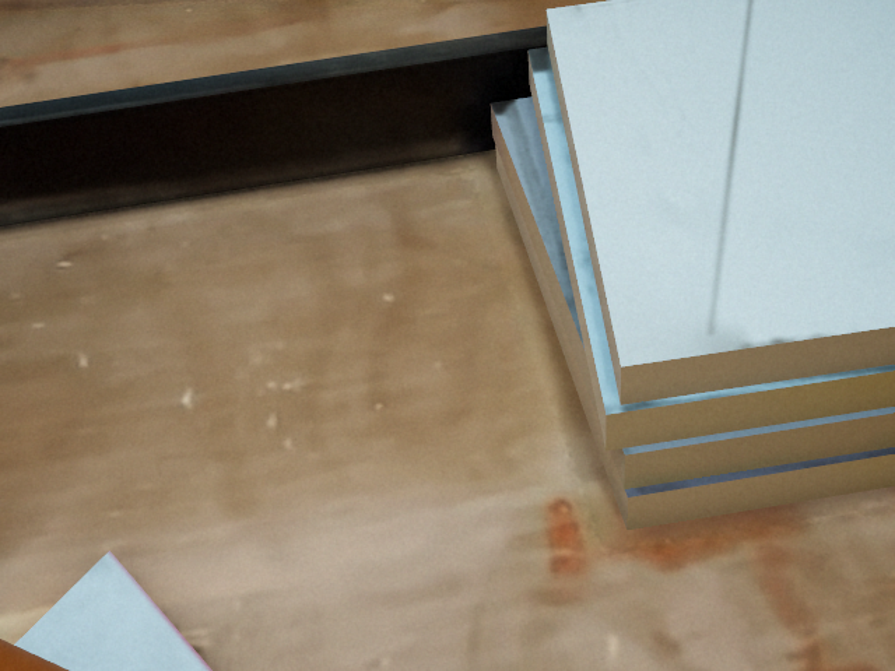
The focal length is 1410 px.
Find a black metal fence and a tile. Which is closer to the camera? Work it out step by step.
Black metal fence: pixel (104, 171), depth ≈ 59.3 cm
Tile: pixel (730, 417), depth ≈ 43.9 cm
Comparison: 43.9 < 59.3
Answer: tile
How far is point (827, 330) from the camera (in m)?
0.43
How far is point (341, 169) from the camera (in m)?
0.61
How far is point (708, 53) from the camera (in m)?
0.54
